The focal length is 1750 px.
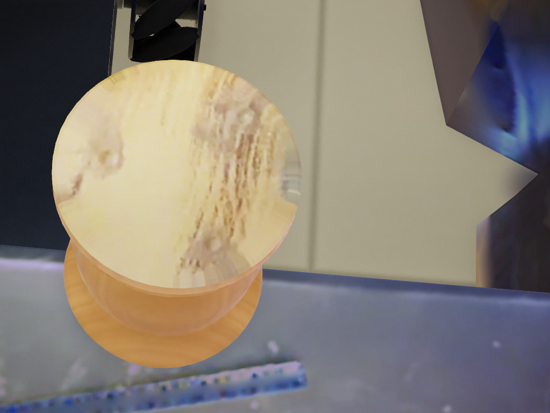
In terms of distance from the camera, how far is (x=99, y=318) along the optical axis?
720mm

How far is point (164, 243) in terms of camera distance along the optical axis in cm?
63.2

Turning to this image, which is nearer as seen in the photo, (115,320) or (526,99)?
(115,320)

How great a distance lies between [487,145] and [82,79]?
0.47 metres

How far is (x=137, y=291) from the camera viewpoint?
65.8 cm

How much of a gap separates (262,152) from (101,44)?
2.225ft

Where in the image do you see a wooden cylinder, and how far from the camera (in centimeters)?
[222, 168], 64.6 centimeters

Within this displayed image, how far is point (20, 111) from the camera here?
1280mm

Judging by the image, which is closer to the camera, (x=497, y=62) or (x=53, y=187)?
(x=53, y=187)

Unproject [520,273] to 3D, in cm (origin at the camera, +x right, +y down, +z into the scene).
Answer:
(20.6, 5.6, 146.8)

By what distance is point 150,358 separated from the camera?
720 millimetres

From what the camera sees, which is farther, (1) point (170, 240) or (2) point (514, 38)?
(2) point (514, 38)

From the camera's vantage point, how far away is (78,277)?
72.5 cm

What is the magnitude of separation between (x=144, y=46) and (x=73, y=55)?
0.23 metres

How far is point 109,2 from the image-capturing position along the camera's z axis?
52.11 inches

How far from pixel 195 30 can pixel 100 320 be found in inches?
31.72

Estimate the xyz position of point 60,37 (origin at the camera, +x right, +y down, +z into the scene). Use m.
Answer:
(-0.160, -0.126, 1.308)

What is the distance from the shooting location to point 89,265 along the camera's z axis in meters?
0.67
